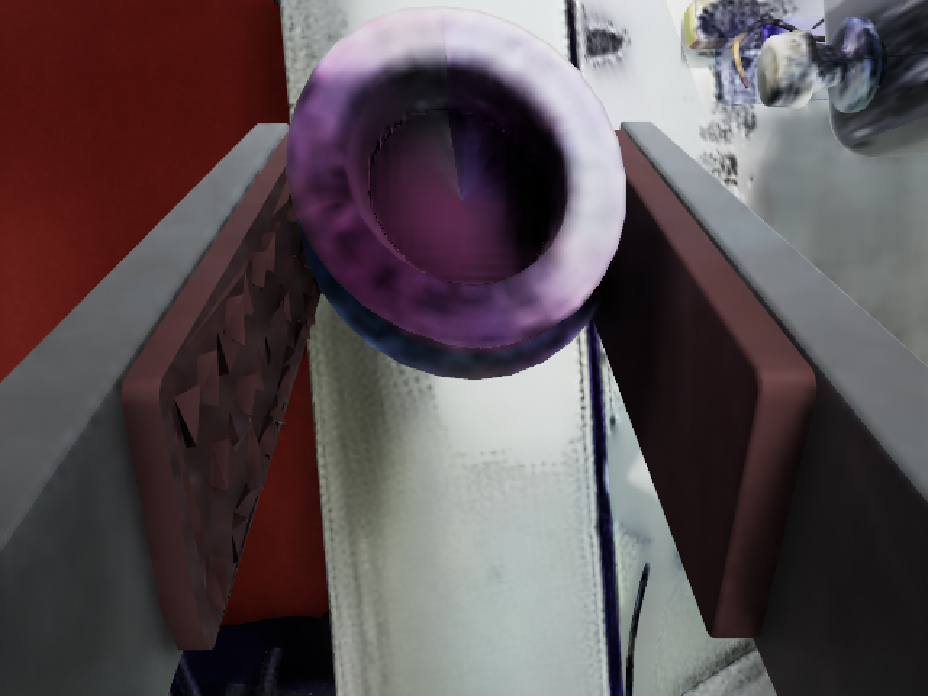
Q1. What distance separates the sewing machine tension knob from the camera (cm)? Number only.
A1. 20

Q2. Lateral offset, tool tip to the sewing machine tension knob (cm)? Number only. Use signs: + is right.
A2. 8

